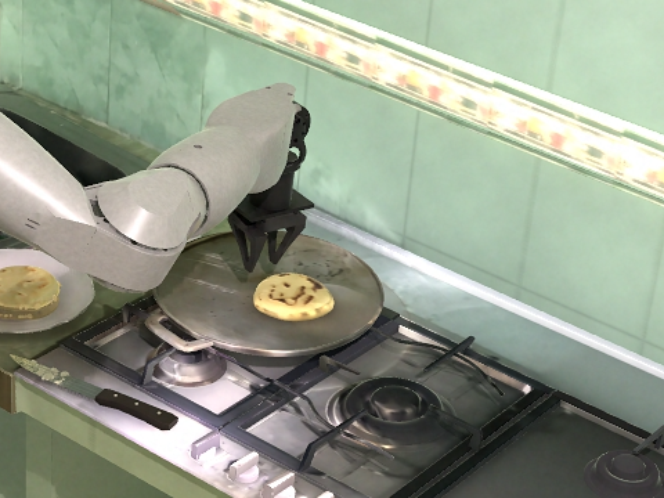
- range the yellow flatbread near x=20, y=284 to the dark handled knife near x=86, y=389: 0.23 m
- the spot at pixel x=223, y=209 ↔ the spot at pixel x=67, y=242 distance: 0.24 m
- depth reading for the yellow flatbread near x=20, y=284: 2.53 m
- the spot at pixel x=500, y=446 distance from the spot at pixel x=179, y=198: 0.57 m
